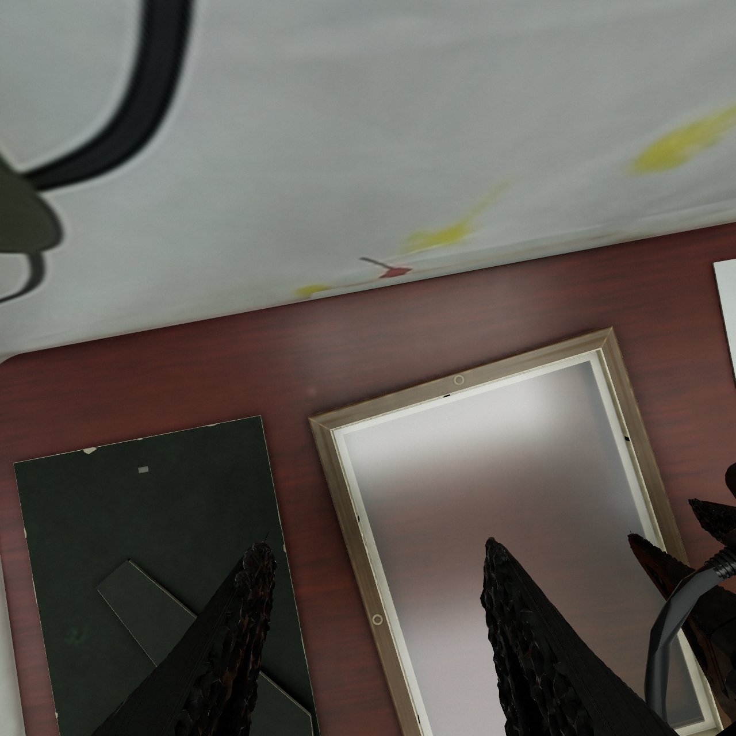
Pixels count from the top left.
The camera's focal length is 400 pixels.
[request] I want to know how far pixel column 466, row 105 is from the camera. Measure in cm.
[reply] 12.9
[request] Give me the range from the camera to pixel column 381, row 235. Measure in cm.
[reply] 21.6
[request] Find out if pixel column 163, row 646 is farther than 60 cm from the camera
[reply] No.
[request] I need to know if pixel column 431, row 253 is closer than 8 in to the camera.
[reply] No.
